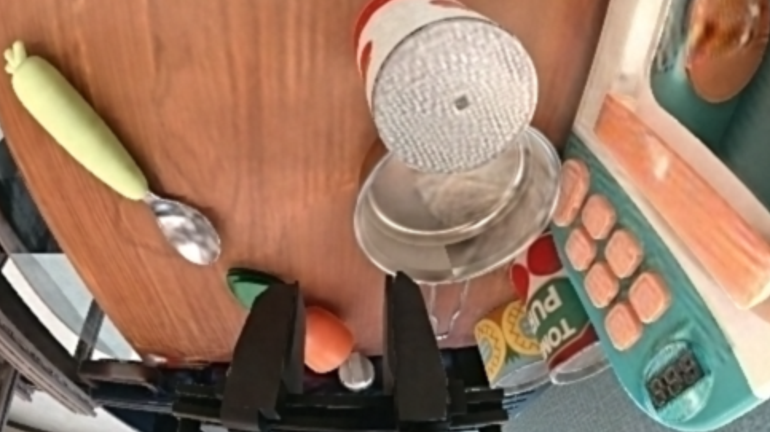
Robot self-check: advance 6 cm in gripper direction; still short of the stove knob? no
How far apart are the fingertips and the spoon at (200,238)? 10.0 cm
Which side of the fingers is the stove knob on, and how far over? right: 0.6 cm
